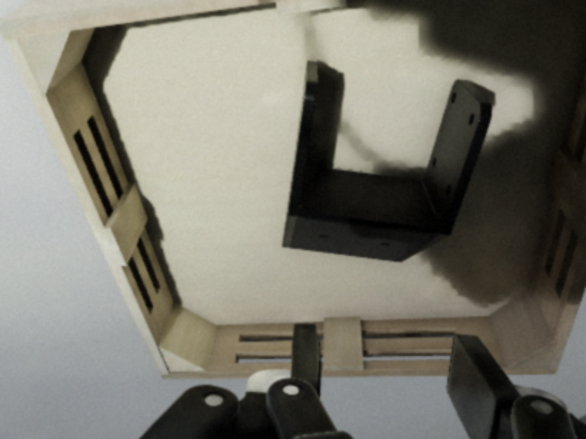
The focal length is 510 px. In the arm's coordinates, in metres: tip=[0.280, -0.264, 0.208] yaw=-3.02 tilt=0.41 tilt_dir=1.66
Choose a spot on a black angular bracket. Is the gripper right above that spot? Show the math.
Black angular bracket: pixel (379, 226)
Going straight down, the gripper lands at: (356, 113)
Error right in the picture ≈ 0.013 m
Error up in the picture ≈ -0.034 m
Picture right, in the arm's axes = (cos(yaw), sin(yaw)) = (cos(-3.02), sin(-3.02)) = (-0.993, -0.121)
Picture up, in the arm's axes = (-sin(yaw), cos(yaw)) = (0.121, -0.993)
Move = error right × picture right + error up × picture up = 0.013 × (-0.993, -0.121) + (-0.034) × (0.121, -0.993) = (-0.017, 0.032) m
Target = tip + move = (0.280, -0.264) + (-0.017, 0.032) = (0.263, -0.232) m
Length of the move = √((-0.017)² + 0.032²) = 0.036 m
Lined up (within 0.02 m)? 0.036 ≥ 0.02, so no
